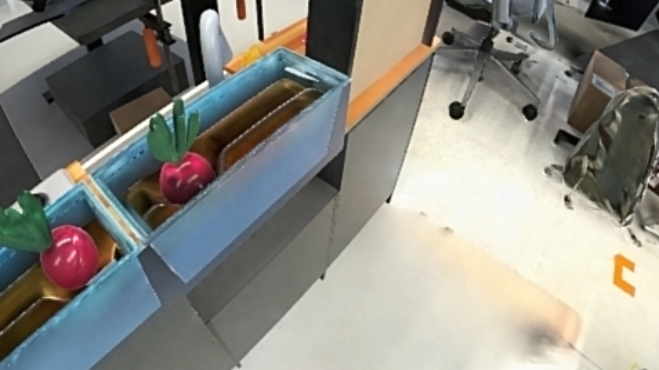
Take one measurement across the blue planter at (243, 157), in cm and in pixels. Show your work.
True span ≈ 14.5 cm
Opposite edges: (192, 100), (279, 198)
Apparent span = √((279 - 192)² + (198 - 100)²) = 131 px
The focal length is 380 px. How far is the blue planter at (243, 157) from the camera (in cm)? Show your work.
Depth = focal length × true span / apparent span = 380 × 14.5 / 131 = 42.1 cm
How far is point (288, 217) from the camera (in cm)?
66.7
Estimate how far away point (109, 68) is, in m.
1.424
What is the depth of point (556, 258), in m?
1.022
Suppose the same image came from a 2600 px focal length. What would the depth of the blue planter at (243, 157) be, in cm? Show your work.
Depth = focal length × true span / apparent span = 2600 × 14.5 / 131 = 287.8 cm
